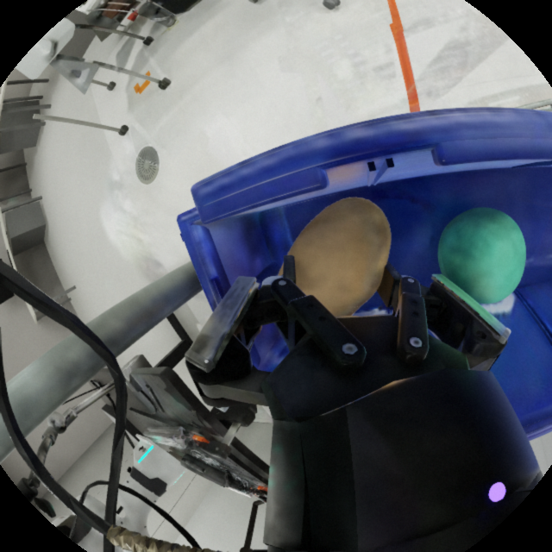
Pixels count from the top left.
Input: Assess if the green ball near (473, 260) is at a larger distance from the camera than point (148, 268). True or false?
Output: False
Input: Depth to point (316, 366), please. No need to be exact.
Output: About 7 centimeters
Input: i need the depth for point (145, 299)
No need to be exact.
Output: About 12 centimeters
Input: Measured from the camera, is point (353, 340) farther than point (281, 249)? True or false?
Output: False
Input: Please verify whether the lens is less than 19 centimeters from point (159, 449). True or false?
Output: False
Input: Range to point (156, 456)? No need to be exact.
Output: About 45 centimeters
